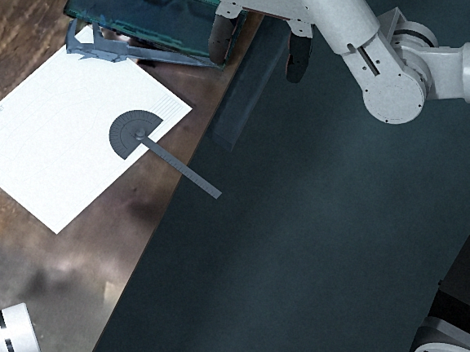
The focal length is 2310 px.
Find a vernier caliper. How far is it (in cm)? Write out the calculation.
Location: (103, 46)
Edges: (66, 36), (214, 67)
Apparent span = √((214 − 66)² + (67 − 36)²) = 151 px
True span ≈ 23.1 cm
Depth = focal length × true span ÷ apparent span = 2310 × 23.1 ÷ 151 = 353.4 cm
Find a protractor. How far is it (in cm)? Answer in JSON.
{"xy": [126, 129], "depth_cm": 344.2}
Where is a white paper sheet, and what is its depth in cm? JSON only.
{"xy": [70, 170], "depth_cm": 340.3}
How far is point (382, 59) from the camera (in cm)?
310.2
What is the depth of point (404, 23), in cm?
322.7
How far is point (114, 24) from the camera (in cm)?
353.6
